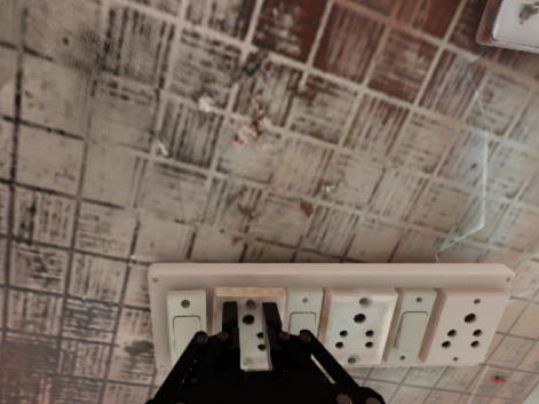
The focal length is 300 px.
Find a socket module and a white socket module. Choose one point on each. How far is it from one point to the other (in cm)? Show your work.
Socket module: pixel (475, 327), depth ≈ 19.2 cm
White socket module: pixel (347, 335), depth ≈ 19.0 cm
Offset across the image ≈ 8.3 cm
Depth offset = 19.2 - 19.0 = 0.2 cm
Distance = √(offset across the image² + depth offset²) = √(8.3² + 0.2²) = 8.3 cm
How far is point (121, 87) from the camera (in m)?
0.15
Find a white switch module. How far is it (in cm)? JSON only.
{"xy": [406, 339], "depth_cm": 19.2}
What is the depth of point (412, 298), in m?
0.18
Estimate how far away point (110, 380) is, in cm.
21.5
